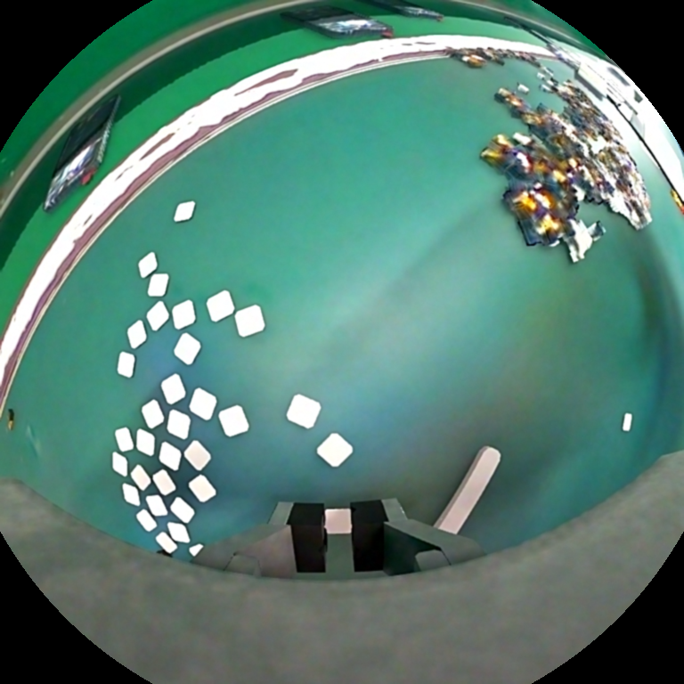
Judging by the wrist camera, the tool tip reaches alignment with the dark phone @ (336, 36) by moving up.
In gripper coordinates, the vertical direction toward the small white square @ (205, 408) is up.
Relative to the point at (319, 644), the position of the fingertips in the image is higher.
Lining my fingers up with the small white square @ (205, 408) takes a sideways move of 0.048 meters left.
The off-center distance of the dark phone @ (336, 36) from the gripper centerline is 0.005 meters left.
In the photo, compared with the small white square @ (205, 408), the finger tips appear lower.
